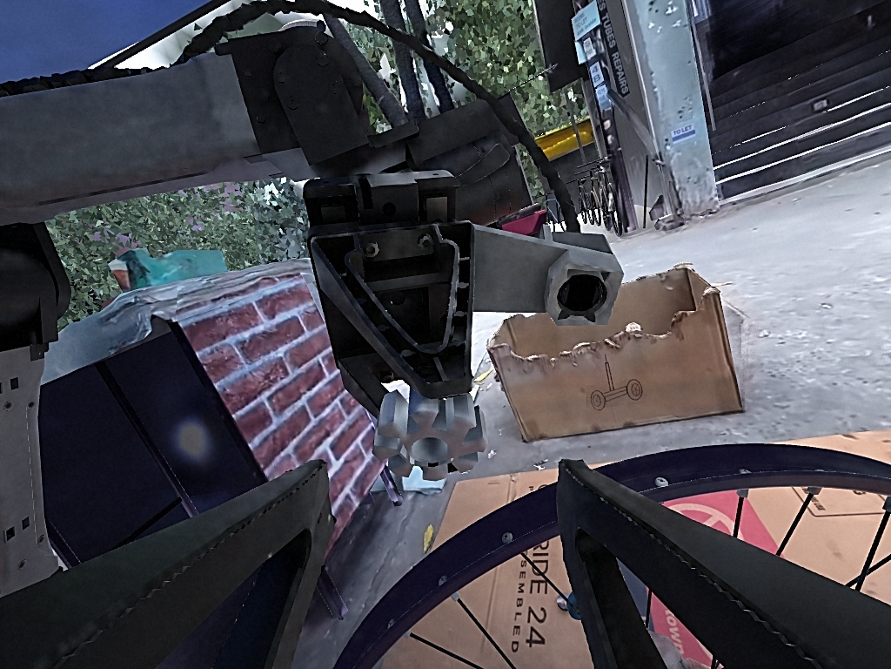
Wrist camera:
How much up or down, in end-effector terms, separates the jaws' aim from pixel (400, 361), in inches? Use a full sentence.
In the wrist camera image, the vertical offset of pixel (400, 361) from the gripper's pointing line is 0.8 inches up.
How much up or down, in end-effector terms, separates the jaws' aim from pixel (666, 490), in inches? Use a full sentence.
In the wrist camera image, the vertical offset of pixel (666, 490) from the gripper's pointing line is 2.5 inches down.
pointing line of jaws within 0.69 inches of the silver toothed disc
yep
